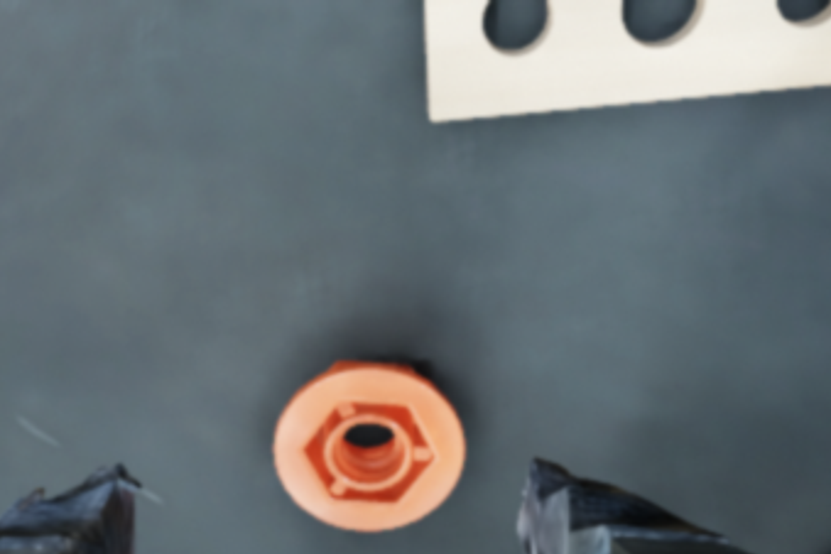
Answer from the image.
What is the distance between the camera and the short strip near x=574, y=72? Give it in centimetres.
17.0 centimetres
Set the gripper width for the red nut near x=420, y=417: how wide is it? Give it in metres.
0.034 metres
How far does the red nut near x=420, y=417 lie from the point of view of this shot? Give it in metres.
0.193 metres
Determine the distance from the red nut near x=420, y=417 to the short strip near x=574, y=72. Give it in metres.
0.061 metres
